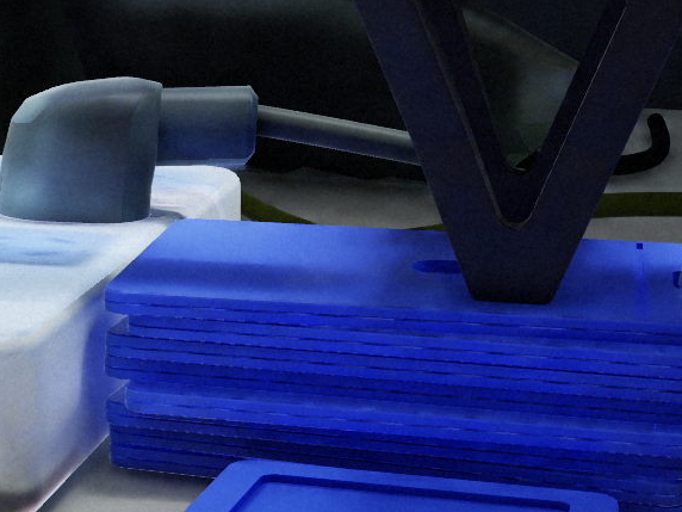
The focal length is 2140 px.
Q1. Okay, the blue card holders near (646, 297) versus the dark grey plug near (105, 124): which one's closer to the camera?
A1. the blue card holders

Q2. Okay, the point at (631, 182) versus the point at (408, 236): which one's closer to the camera?
A2. the point at (408, 236)

Q3. Compute the depth of the point at (314, 117) in camera coordinates.
A3. about 471 mm

Q4. Checking: how far is the blue card holders near (646, 297) from the dark grey plug near (105, 124)?
A4. about 131 mm

